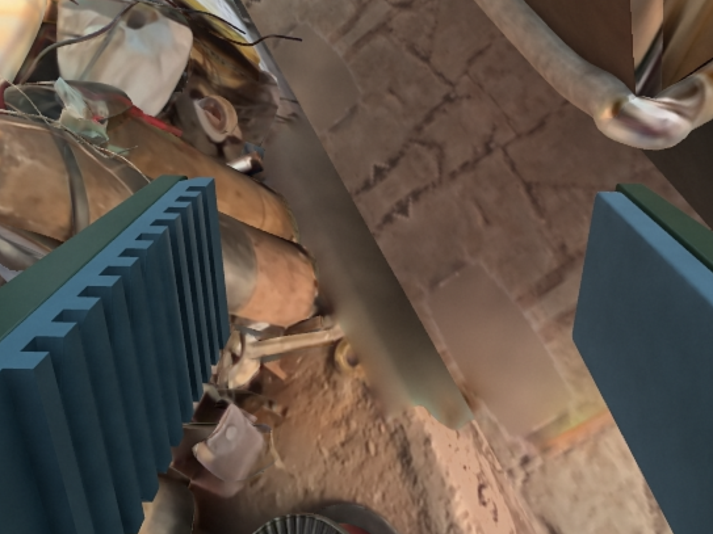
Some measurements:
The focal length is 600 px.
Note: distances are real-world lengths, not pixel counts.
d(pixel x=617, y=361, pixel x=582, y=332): 13 mm.
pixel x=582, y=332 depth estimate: 82 mm.
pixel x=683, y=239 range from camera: 60 mm.
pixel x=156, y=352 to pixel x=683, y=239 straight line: 55 mm.
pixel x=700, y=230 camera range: 62 mm.
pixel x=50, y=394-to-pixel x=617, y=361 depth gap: 27 mm.
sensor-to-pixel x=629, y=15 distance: 265 mm.
